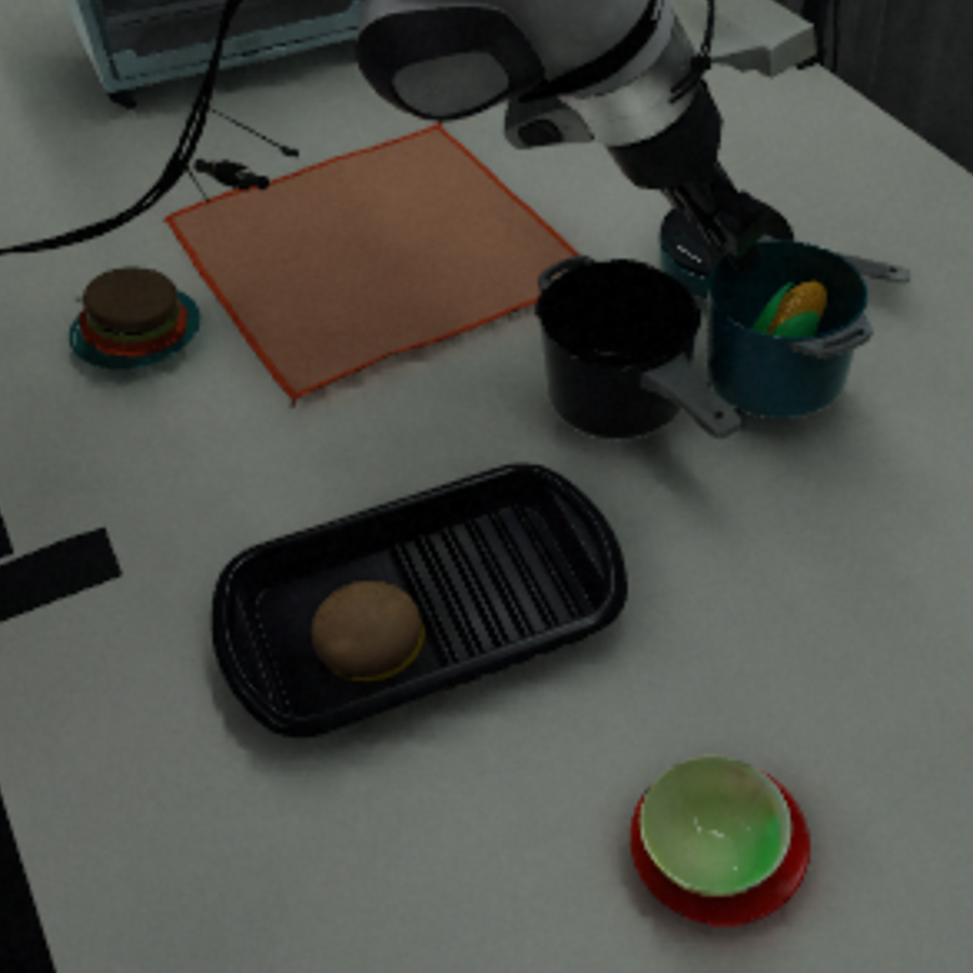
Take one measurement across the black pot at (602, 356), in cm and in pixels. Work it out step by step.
Physical size ≈ 13.5 cm
Edges: (634, 259), (639, 438)
Apparent size = sqrt((639 - 634)^2 + (438 - 259)^2) = 179 px
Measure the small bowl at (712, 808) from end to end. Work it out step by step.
Physical size ≈ 8.0 cm
Edges: (641, 826), (789, 826)
Apparent size = 789 - 641 = 148 px
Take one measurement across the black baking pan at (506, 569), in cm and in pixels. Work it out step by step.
Physical size ≈ 25.7 cm
Edges: (219, 662), (614, 531)
Apparent size = sqrt((614 - 219)^2 + (662 - 531)^2) = 416 px
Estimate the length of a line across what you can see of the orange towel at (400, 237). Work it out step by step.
Physical size ≈ 27.5 cm
Edges: (228, 312), (511, 190)
Apparent size = sqrt((511 - 228)^2 + (312 - 190)^2) = 308 px
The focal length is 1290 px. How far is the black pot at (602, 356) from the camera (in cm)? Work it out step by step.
Distance = focal length * physical size / apparent size = 1290 * 13.5 / 179 = 97.3 cm
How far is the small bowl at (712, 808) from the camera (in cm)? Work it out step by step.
Distance = focal length * physical size / apparent size = 1290 * 8.0 / 148 = 69.7 cm
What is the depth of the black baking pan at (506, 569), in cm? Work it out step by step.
Distance = focal length * physical size / apparent size = 1290 * 25.7 / 416 = 79.7 cm
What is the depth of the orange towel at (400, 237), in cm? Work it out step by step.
Distance = focal length * physical size / apparent size = 1290 * 27.5 / 308 = 115.2 cm
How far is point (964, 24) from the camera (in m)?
1.279
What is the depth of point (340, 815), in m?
0.737
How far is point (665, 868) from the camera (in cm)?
69.3
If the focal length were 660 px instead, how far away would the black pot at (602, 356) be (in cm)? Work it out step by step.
Distance = focal length * physical size / apparent size = 660 * 13.5 / 179 = 49.8 cm
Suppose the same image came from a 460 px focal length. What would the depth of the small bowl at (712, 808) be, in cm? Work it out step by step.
Distance = focal length * physical size / apparent size = 460 * 8.0 / 148 = 24.9 cm
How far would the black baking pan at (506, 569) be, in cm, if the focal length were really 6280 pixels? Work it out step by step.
Distance = focal length * physical size / apparent size = 6280 * 25.7 / 416 = 388.0 cm
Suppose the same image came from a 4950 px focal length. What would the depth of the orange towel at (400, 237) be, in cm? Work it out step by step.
Distance = focal length * physical size / apparent size = 4950 * 27.5 / 308 = 442.0 cm
